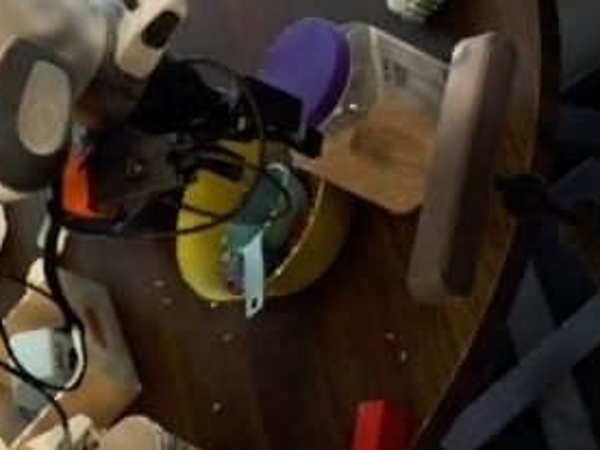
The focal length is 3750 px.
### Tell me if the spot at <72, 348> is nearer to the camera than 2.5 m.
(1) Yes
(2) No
2

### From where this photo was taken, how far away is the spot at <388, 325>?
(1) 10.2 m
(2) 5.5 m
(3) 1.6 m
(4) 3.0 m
4

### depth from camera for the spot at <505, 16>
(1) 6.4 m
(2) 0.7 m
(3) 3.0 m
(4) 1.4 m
3

